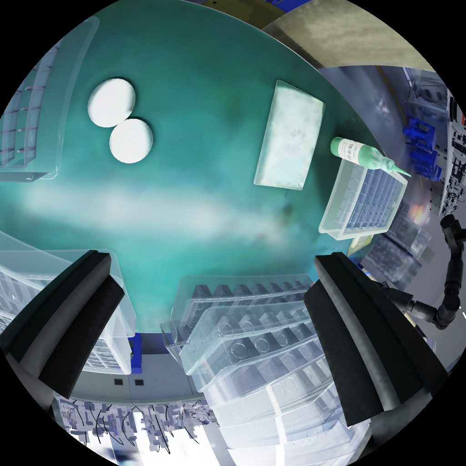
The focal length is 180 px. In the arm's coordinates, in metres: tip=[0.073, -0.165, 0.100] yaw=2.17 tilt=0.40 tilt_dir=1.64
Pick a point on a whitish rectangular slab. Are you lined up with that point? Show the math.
Whitish rectangular slab: at (285, 146)
Going straight down, the gripper lands at: (178, 170)
Error right in the image: about 0.145 m
Error up in the image: about 0.022 m
Image right, in the arm's axes = (cos(yaw), sin(yaw)) = (cos(2.17), sin(2.17)) = (-0.564, 0.826)
Image up, in the arm's axes = (-sin(yaw), cos(yaw)) = (-0.826, -0.564)
Move = error right * image right + error up * image up = 0.145 * (-0.564, 0.826) + 0.022 * (-0.826, -0.564) = (-0.100, 0.107) m
New position = tip + move = (0.073, -0.165) + (-0.100, 0.107) = (-0.027, -0.058) m
Length of the move = sqrt((-0.100)^2 + 0.107^2) = 0.146 m
Lined up (within 0.02 m)? 0.146 >= 0.02, so no
